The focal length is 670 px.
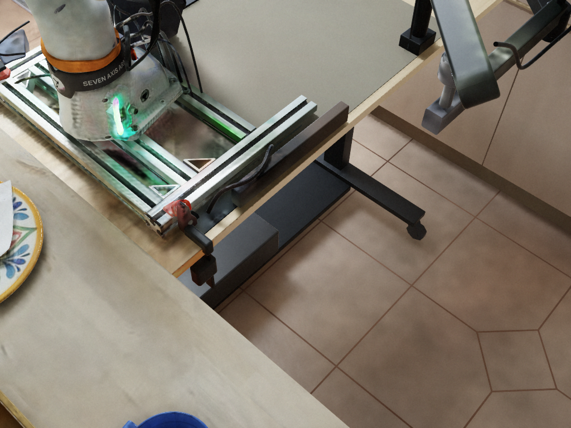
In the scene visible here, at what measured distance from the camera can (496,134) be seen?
2.114 m

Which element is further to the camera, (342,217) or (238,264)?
(342,217)

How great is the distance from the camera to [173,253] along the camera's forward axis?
108.2cm

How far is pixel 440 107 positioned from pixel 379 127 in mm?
1833

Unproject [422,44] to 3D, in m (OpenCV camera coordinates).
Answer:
(0.278, -0.343, 1.364)

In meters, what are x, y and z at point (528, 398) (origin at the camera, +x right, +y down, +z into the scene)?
(0.665, 0.505, 1.847)

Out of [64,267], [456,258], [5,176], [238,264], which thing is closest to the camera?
[64,267]

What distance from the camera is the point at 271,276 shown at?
2.068 metres

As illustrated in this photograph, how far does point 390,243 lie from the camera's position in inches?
84.91

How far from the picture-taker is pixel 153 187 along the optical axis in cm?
112.9

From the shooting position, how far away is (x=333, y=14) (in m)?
1.457

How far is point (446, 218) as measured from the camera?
222.4cm

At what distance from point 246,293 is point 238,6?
889mm

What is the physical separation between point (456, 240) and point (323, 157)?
508 millimetres

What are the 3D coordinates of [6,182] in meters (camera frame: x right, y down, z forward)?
(-0.434, -0.049, 1.049)

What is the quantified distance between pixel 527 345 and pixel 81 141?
1400 mm

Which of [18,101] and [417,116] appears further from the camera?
[417,116]

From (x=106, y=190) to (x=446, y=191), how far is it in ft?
4.672

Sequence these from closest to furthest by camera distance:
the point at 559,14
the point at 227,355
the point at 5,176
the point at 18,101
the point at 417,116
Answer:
the point at 559,14 < the point at 227,355 < the point at 5,176 < the point at 18,101 < the point at 417,116

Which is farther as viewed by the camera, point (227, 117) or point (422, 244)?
point (422, 244)

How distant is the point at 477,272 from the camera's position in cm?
209.6

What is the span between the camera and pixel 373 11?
146.5 centimetres

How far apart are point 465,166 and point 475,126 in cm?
22.8
